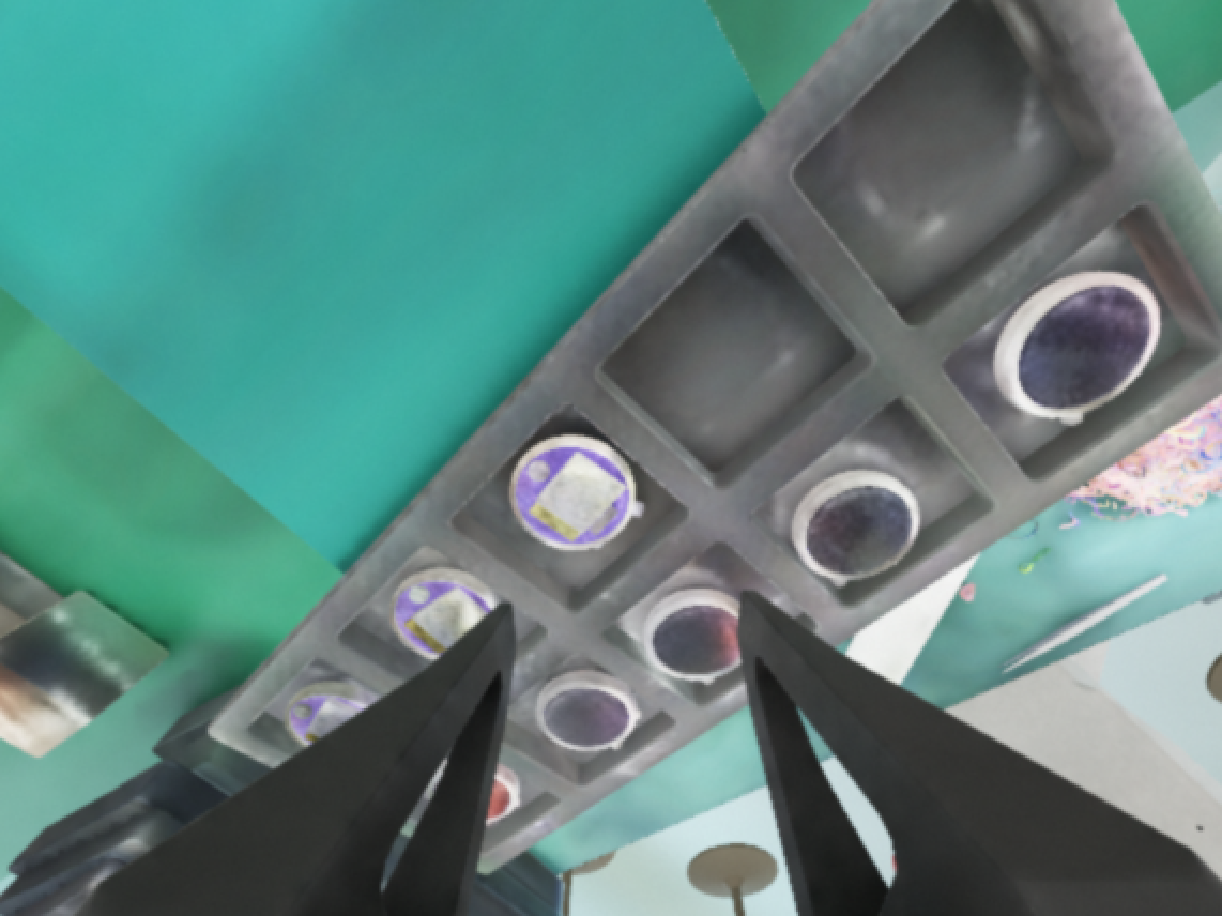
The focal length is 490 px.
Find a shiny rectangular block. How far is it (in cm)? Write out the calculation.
Position in the image: (24, 668)
Endpoints: (12, 630), (89, 722)
Size in the image = sqrt((89 - 12)**2 + (722 - 630)**2) = 120 px
True size ~ 8.3 cm
Distance from the camera = focal length * true size / size in the image = 490 * 8.3 / 120 = 33.9 cm
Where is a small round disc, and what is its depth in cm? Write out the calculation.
Position in the image: (578, 474)
Endpoints: (535, 445), (610, 539)
Size in the image = sqrt((610 - 535)**2 + (539 - 445)**2) = 120 px
True size ~ 4.6 cm
Distance from the camera = focal length * true size / size in the image = 490 * 4.6 / 120 = 18.8 cm
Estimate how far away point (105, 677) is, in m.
0.371
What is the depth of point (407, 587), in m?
0.192
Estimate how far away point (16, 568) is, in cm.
37.8
